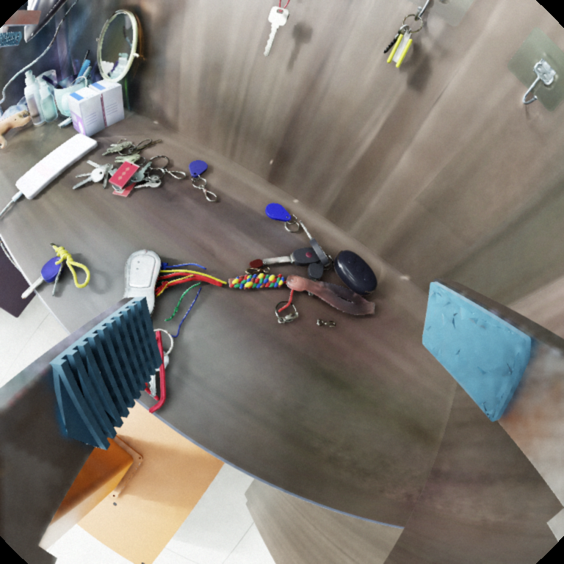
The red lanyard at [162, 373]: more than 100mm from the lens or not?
Yes
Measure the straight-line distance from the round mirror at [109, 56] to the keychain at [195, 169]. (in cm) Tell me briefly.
A string stretched from the round mirror at [109, 56] to the keychain at [195, 169] would measure 32.5cm.
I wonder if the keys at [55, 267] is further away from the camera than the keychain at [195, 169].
No
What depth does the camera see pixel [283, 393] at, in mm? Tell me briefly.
Pixel [283, 393] sits 267mm from the camera.
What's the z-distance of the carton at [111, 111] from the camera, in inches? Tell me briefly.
From where the picture was taken, the carton at [111, 111] is about 13.7in away.
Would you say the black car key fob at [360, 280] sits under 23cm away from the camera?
No
